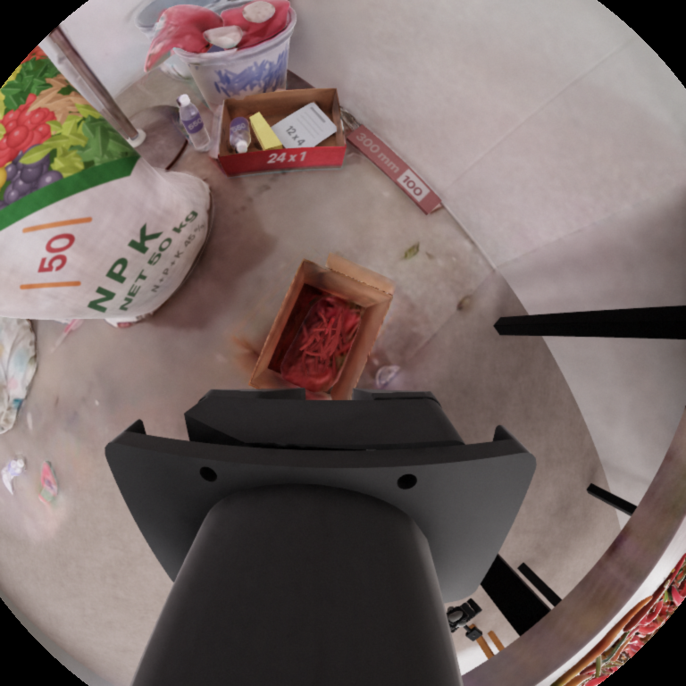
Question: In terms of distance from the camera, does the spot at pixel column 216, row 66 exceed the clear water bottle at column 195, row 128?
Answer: No

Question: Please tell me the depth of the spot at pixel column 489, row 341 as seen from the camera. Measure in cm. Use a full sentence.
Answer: The estimated depth of the spot at pixel column 489, row 341 from the camera is 80 centimeters.

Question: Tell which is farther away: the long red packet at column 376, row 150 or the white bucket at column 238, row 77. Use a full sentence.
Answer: Measured from the camera, the farther of the long red packet at column 376, row 150 and the white bucket at column 238, row 77 is the long red packet.

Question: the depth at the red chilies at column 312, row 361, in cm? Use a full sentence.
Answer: In this image, the depth of the red chilies at column 312, row 361 is roughly 66 centimeters.

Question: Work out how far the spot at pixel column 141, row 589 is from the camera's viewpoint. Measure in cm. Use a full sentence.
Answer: Seen from the camera, the spot at pixel column 141, row 589 lies at a depth of 68 centimeters.

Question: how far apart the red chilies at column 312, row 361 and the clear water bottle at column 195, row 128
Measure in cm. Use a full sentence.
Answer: The distance separating the red chilies at column 312, row 361 and the clear water bottle at column 195, row 128 is roughly 70 centimeters.

